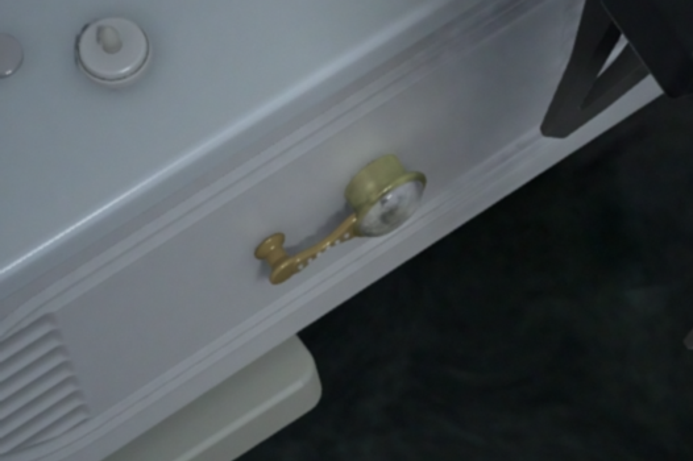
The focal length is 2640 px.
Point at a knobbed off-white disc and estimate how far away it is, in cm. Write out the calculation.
Position in the image: (120, 65)
Edges: (80, 69), (147, 36)
Apparent size = sqrt((147 - 80)^2 + (69 - 36)^2) = 75 px
Real size: about 3.0 cm
Distance = focal length * real size / apparent size = 2640 * 3.0 / 75 = 105.6 cm
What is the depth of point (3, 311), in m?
1.119
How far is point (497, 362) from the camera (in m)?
1.495
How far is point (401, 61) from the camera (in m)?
1.167
